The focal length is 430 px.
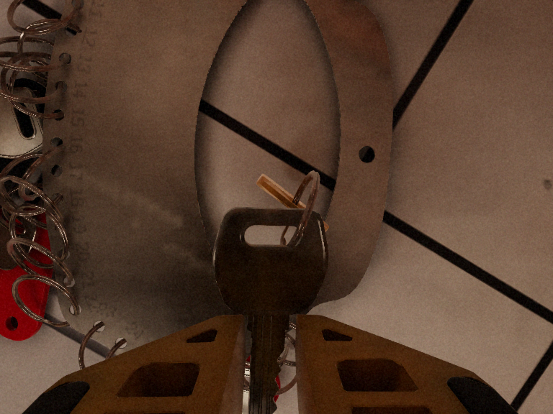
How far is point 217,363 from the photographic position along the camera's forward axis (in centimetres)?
6.8

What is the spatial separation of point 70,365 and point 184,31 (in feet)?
0.433

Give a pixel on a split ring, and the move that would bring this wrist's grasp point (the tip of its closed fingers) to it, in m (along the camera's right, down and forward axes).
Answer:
[27, 177], offset (-0.077, -0.037, 0.041)

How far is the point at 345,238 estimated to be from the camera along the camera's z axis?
156 millimetres

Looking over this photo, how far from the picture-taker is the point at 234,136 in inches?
6.29

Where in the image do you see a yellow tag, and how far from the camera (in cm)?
(267, 186), 10.3 cm

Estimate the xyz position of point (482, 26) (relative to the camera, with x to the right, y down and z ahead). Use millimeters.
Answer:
(75, -66, 157)

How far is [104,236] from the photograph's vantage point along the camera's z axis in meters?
0.146

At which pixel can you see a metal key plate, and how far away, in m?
(132, 217), 0.147 m

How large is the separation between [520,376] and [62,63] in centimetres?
20.1

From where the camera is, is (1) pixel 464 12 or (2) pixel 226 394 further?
(1) pixel 464 12

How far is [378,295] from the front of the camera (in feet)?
0.541

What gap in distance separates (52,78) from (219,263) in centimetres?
9.8

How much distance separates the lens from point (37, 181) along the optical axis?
161 mm

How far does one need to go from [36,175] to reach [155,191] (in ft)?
0.165

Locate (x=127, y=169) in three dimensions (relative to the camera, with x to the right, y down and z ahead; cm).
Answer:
(-5.1, -1.3, 14.6)

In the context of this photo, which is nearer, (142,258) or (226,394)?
(226,394)

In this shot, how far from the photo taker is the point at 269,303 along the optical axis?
92mm

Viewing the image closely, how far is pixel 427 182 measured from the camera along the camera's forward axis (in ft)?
0.530
